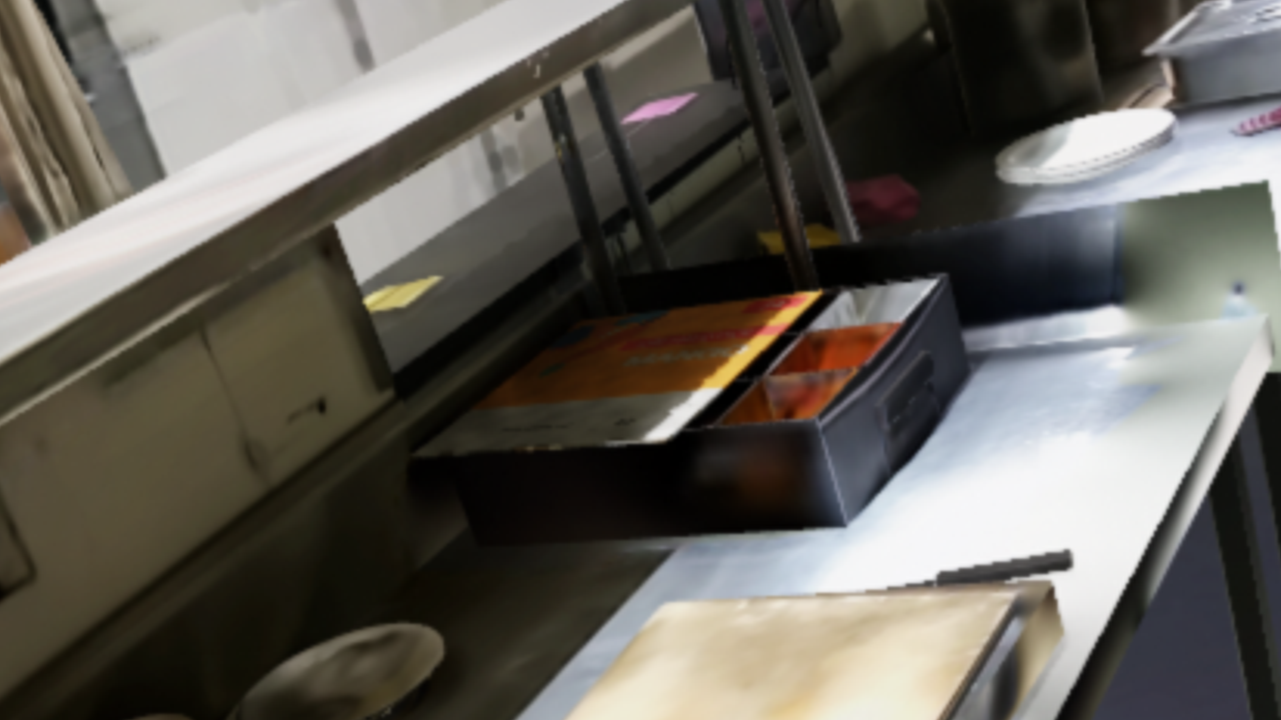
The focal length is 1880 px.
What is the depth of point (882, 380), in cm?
167.4
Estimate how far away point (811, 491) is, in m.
1.608
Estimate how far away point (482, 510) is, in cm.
179.9
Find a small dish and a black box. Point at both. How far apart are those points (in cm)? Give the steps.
Small dish: at (296, 696), depth ≈ 162.6 cm
Black box: at (578, 482), depth ≈ 172.4 cm
Gap in the image plane ≈ 30.8 cm
Depth gap = 172.4 − 162.6 = 9.8 cm
Straight-line distance = √(gap in the image plane² + depth gap²) = √(30.8² + 9.8²) = 32.3 cm
